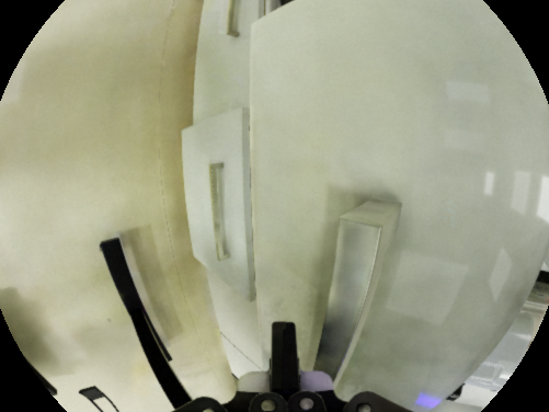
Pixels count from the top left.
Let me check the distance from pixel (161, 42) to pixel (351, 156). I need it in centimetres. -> 85.3 centimetres
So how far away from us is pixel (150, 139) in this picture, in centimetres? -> 58.2 centimetres
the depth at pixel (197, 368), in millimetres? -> 863 millimetres
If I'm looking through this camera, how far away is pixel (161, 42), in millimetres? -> 492 millimetres
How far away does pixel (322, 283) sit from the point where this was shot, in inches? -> 3.9 inches
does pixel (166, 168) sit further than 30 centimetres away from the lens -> yes
